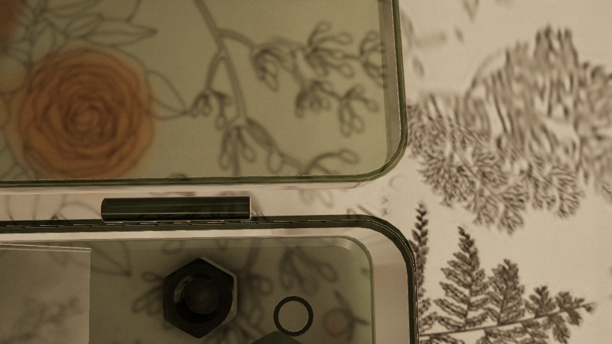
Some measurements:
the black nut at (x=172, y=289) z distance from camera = 15.9 cm.
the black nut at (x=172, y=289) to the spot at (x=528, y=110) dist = 10.8 cm.
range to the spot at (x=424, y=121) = 17.8 cm.
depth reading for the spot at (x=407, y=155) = 17.7 cm.
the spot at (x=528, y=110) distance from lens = 17.9 cm.
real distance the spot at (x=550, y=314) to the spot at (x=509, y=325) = 1.2 cm.
